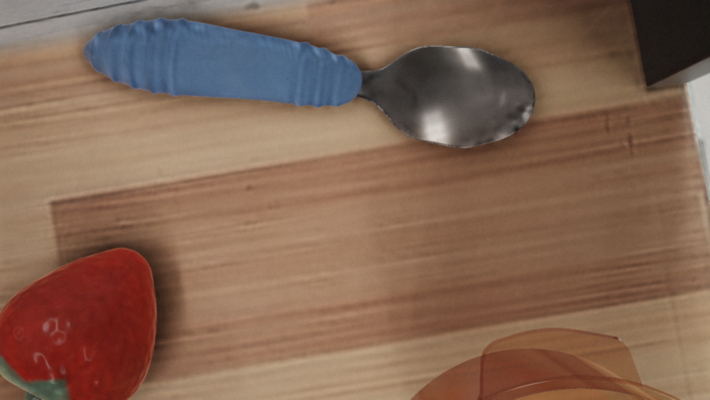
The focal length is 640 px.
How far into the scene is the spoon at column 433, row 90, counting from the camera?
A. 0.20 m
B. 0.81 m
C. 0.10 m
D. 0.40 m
A
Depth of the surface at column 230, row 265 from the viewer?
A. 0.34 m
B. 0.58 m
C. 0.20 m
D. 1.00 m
C
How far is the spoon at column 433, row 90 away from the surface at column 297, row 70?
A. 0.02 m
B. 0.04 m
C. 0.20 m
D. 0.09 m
B
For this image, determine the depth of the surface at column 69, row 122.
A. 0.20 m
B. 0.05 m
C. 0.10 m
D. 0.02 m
A
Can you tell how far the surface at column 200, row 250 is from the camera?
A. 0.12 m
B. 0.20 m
B
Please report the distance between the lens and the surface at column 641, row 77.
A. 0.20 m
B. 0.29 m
A
